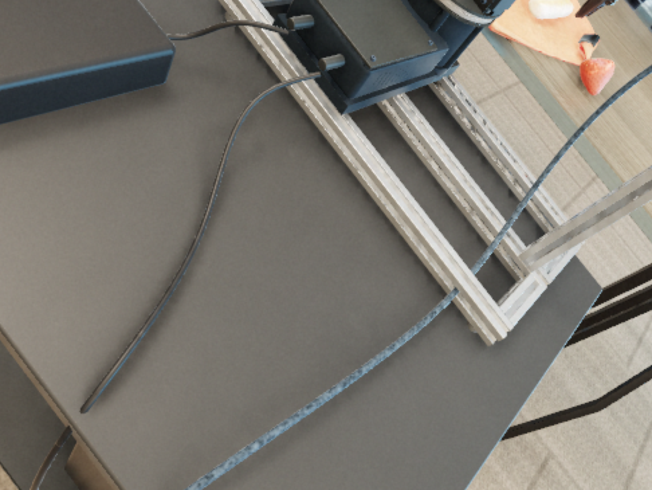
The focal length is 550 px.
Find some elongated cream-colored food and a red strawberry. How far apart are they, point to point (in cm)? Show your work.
Elongated cream-colored food: pixel (552, 6), depth ≈ 69.5 cm
Red strawberry: pixel (597, 69), depth ≈ 66.5 cm
Difference in the image plane ≈ 10.2 cm
Depth difference = 69.5 − 66.5 = 3.0 cm
Straight-line distance = √(difference in the image plane² + depth difference²) = √(10.2² + 3.0²) = 10.6 cm
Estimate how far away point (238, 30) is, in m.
0.477
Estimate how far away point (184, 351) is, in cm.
32.9
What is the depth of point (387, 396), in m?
0.389
